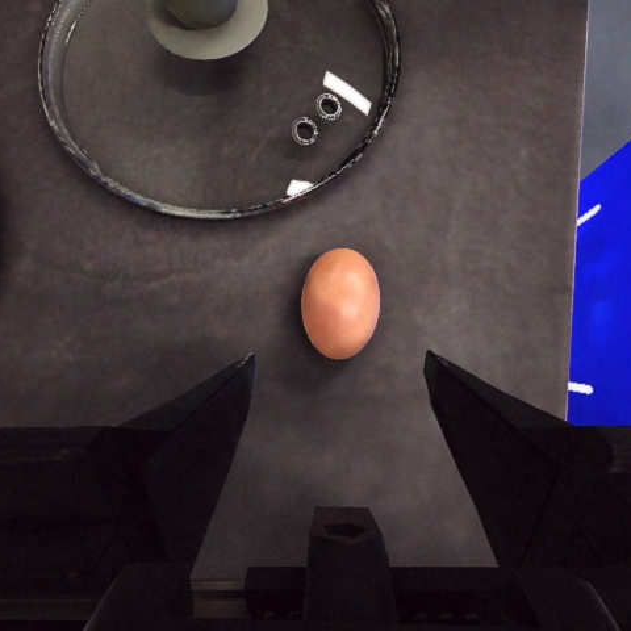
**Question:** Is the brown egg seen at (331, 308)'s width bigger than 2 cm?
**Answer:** Yes

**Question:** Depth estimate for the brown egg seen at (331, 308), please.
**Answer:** About 15.3 cm

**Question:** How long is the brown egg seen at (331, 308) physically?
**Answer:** About 5.7 cm

